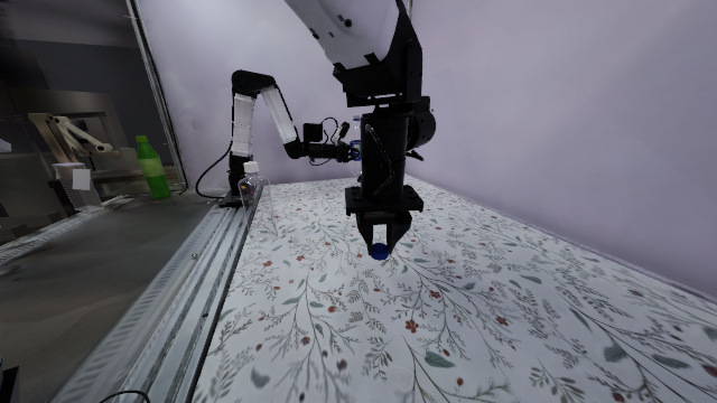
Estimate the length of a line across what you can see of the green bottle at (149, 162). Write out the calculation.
True size: about 22.8 cm
Edge pixels: (140, 135), (161, 197)
Apparent size = sqrt((161 - 140)^2 + (197 - 135)^2) = 65 px
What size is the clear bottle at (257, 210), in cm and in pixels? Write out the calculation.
True size: about 16.1 cm
Edge pixels: (252, 172), (262, 241)
Apparent size = sqrt((262 - 252)^2 + (241 - 172)^2) = 70 px
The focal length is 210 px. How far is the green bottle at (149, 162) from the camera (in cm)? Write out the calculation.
Distance = focal length * true size / apparent size = 210 * 22.8 / 65 = 73.7 cm
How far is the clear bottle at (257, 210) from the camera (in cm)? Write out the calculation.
Distance = focal length * true size / apparent size = 210 * 16.1 / 70 = 48.3 cm
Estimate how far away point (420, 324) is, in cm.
29.7
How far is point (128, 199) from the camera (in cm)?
81.1
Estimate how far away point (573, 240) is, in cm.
50.8
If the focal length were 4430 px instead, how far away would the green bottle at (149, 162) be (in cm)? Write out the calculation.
Distance = focal length * true size / apparent size = 4430 * 22.8 / 65 = 1553.9 cm
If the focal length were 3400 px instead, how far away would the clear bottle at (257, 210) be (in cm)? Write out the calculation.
Distance = focal length * true size / apparent size = 3400 * 16.1 / 70 = 782.0 cm
